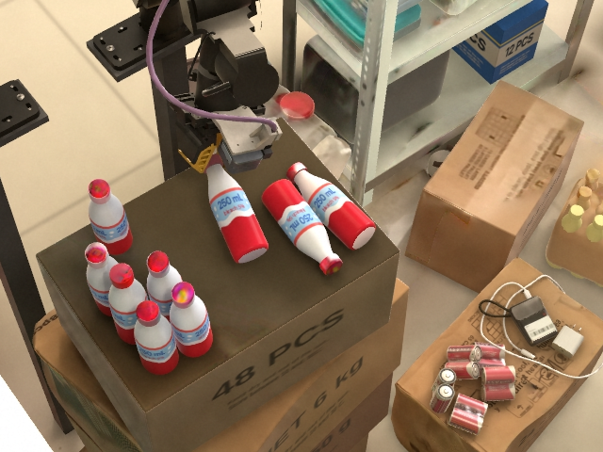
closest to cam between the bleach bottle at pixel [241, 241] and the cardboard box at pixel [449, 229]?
bleach bottle
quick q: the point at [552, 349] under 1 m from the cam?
Nope.
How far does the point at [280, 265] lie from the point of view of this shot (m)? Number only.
1.51
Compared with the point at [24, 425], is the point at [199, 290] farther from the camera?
Yep.
